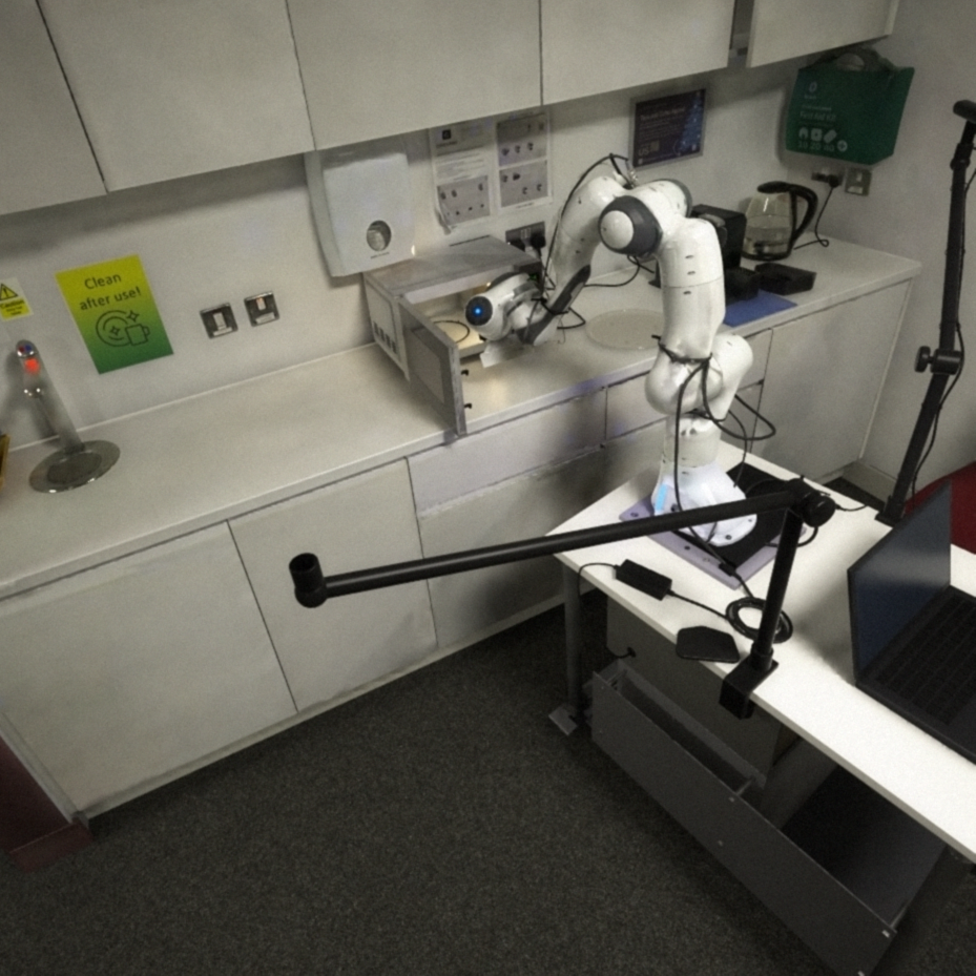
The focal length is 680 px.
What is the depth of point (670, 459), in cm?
143.8
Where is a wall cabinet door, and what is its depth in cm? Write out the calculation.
Pixel: (222, 59)
Endpoints: (54, 46), (285, 0)
Size in the image = √((285 - 54)² + (46 - 0)²) = 236 px
Real size ≈ 44.5 cm
Distance = focal length × real size / size in the image = 680 × 44.5 / 236 = 128.2 cm
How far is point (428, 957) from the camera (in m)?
1.528
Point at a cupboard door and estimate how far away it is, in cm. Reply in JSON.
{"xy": [192, 649], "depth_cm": 167.4}
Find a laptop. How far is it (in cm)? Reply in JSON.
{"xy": [914, 648], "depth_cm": 117.2}
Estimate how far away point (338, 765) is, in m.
1.934
